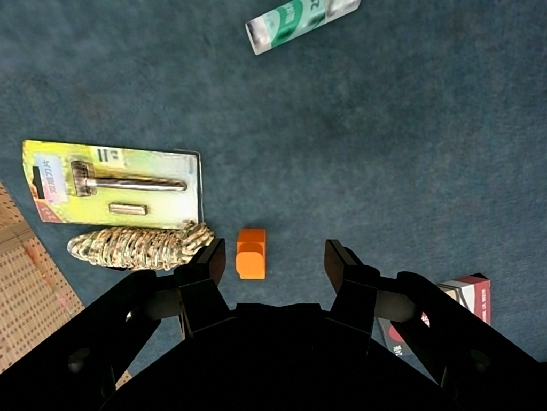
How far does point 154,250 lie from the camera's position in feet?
0.798

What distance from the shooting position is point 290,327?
7.0cm

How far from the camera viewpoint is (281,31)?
0.198 meters

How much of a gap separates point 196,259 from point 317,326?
0.253ft

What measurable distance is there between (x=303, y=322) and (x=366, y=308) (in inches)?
0.81

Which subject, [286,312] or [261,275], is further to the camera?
[261,275]

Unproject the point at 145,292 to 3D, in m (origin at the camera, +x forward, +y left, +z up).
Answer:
(0.090, 0.052, -0.036)

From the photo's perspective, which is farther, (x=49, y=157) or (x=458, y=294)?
(x=458, y=294)

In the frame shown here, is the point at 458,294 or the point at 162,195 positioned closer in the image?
the point at 162,195

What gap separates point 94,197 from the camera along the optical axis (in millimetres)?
259

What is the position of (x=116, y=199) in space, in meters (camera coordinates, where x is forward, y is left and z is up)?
(0.260, 0.186, 0.007)

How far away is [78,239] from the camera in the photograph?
26.1 centimetres

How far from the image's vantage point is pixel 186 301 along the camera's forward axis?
7.3 centimetres

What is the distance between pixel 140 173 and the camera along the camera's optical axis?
25.1 cm

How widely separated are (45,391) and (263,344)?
0.053m

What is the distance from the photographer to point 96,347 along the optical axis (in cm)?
6.6

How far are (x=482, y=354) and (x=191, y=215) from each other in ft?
0.859
